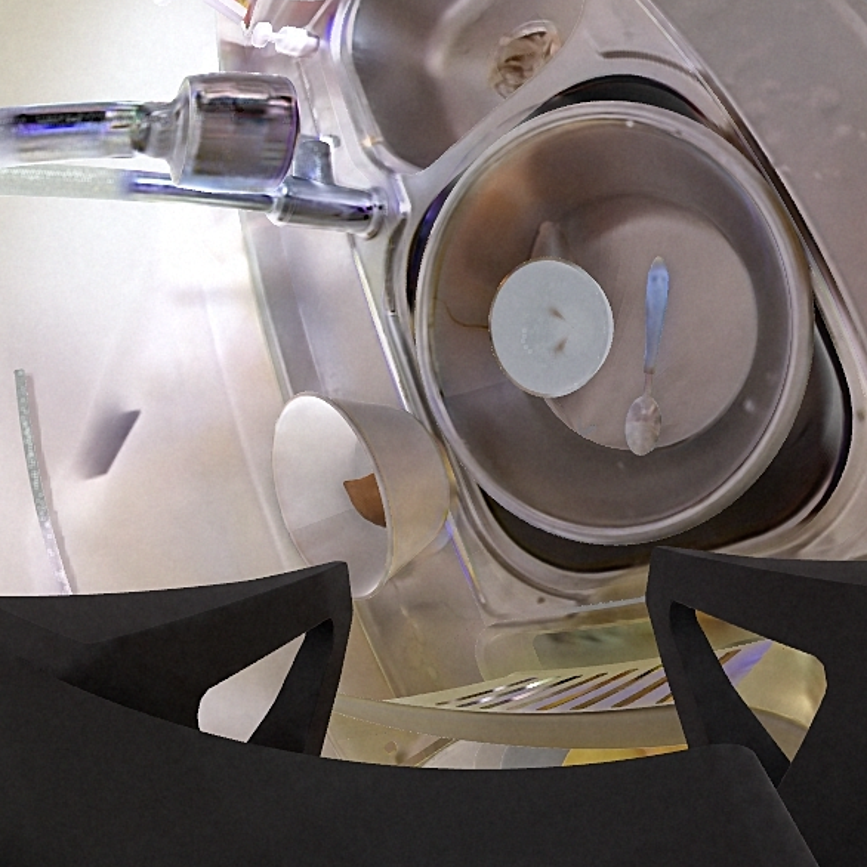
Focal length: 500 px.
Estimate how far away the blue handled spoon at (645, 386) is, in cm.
40.1
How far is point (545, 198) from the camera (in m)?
0.412
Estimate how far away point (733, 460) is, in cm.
29.6
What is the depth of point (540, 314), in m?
0.442
